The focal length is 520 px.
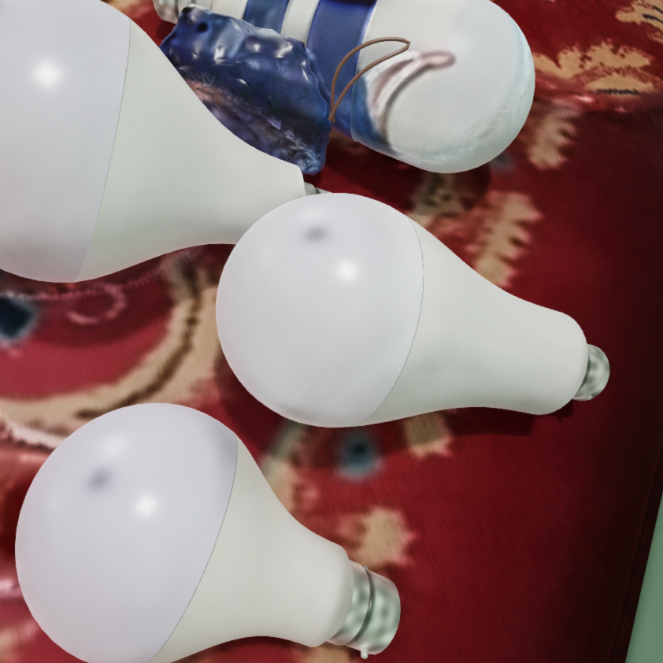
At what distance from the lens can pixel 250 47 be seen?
7.24 inches

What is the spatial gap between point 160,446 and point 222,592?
0.034m

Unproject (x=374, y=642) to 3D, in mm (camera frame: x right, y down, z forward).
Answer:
(12, 86, 146)

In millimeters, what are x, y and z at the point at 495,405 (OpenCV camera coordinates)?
(55, 25, 178)

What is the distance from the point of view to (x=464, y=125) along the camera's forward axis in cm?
19.1

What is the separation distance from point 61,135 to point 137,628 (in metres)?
0.107

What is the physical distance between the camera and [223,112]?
0.634 ft

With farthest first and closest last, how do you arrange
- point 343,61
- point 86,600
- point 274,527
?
1. point 343,61
2. point 274,527
3. point 86,600

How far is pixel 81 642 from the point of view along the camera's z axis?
10.5 centimetres

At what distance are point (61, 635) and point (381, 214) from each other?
0.394 feet

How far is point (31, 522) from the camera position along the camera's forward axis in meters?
0.108

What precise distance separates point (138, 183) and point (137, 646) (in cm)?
10.6

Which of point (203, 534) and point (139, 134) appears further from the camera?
point (139, 134)

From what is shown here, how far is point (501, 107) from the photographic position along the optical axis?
19.0cm

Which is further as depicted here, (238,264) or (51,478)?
(238,264)

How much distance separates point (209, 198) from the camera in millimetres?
156

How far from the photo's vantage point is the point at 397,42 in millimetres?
184
